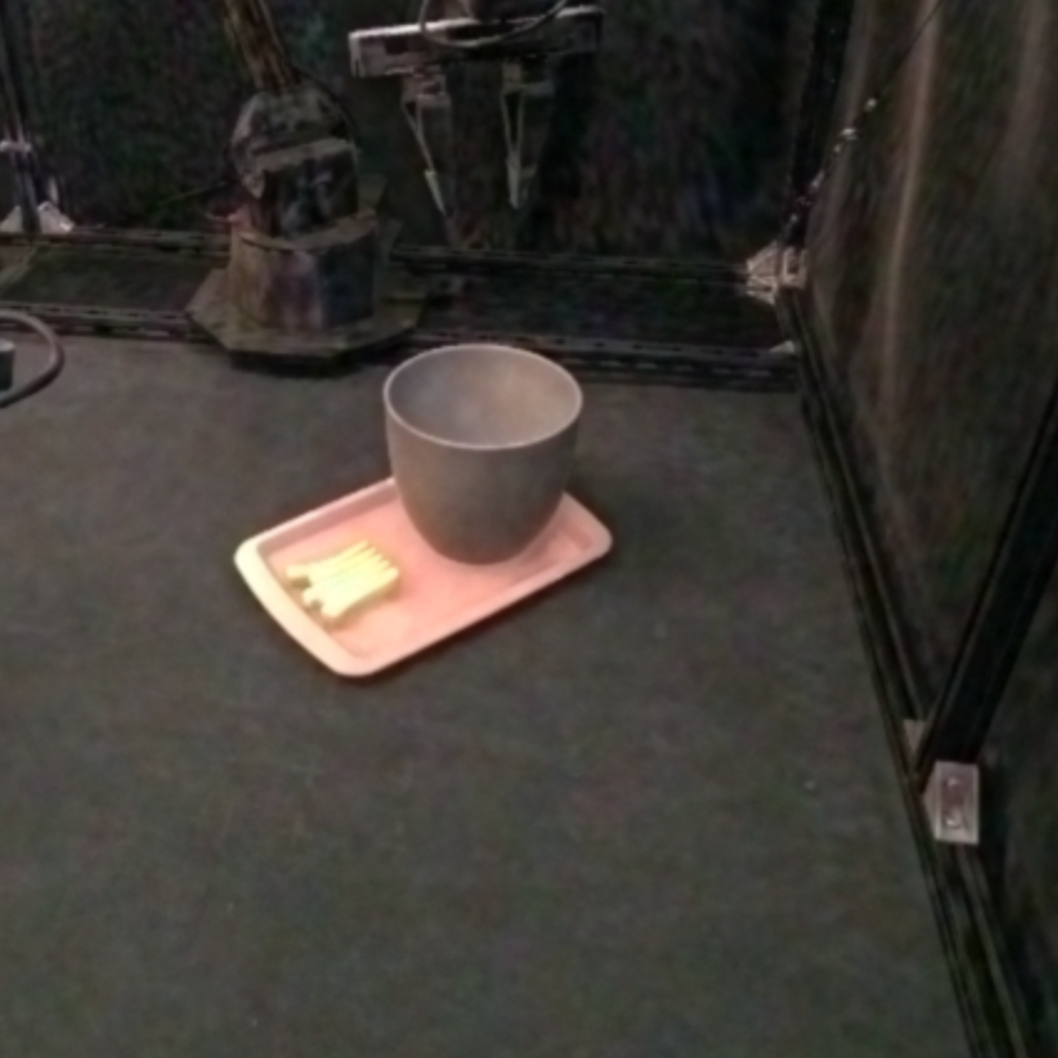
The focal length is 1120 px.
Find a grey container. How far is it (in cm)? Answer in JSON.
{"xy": [514, 461], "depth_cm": 65.8}
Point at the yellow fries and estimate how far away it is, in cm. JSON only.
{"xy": [377, 578], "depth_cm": 70.2}
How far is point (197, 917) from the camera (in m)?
0.528
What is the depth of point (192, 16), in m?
1.104
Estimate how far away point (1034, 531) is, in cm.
46.5
